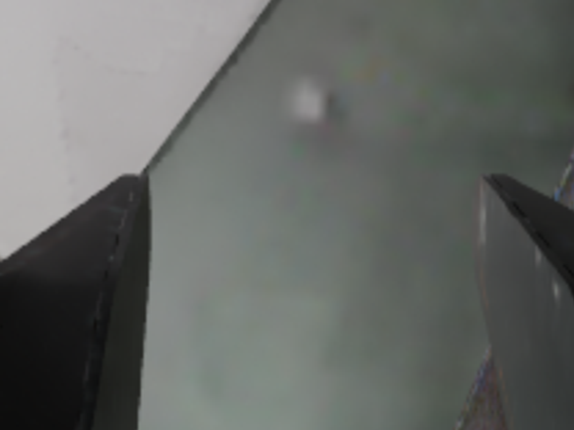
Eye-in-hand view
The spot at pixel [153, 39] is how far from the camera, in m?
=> approx. 0.281 meters
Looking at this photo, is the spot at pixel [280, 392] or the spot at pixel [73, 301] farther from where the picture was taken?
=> the spot at pixel [280, 392]
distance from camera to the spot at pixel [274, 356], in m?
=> approx. 0.270 meters
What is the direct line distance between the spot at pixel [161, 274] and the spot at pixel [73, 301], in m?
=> approx. 0.191 meters
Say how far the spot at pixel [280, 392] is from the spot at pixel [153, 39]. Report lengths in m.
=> approx. 0.067 meters
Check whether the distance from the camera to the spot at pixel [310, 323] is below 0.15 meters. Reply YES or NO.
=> NO
